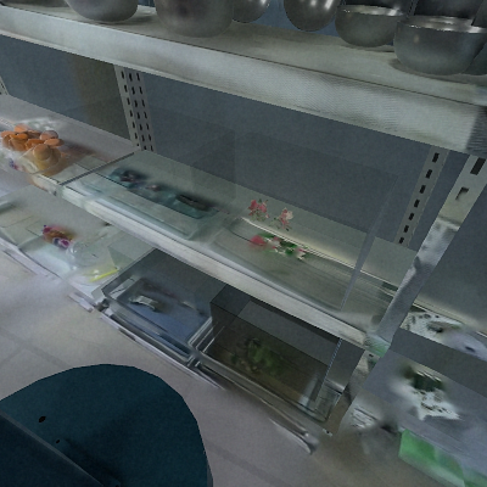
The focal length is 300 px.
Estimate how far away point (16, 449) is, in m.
0.339
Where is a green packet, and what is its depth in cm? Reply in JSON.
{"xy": [451, 471], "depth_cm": 83.1}
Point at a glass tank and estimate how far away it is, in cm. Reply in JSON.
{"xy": [255, 346], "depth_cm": 85.8}
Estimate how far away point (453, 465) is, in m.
0.843
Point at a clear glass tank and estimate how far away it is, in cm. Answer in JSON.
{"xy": [139, 162], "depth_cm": 64.3}
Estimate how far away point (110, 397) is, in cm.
68.8
